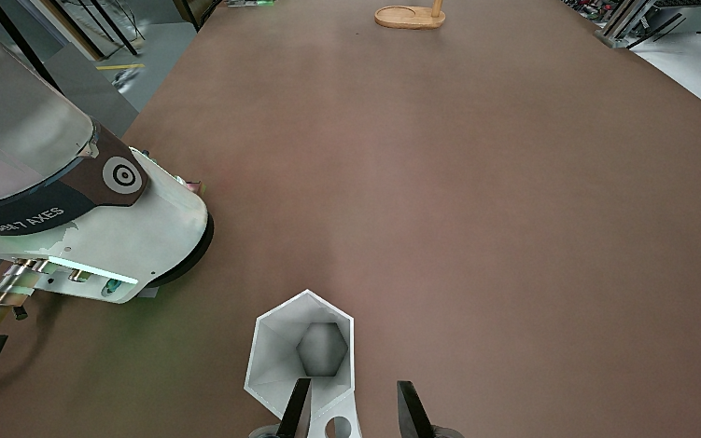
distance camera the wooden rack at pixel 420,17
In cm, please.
The camera is 66.7 cm from the wooden rack at pixel 420,17.
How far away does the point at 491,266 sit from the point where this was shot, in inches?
I'd estimate 11.4 in.
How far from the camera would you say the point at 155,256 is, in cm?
25.0 cm from the camera.
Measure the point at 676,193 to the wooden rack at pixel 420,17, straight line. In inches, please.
I get 28.7 in.
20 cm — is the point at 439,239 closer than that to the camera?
No
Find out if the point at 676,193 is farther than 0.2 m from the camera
Yes
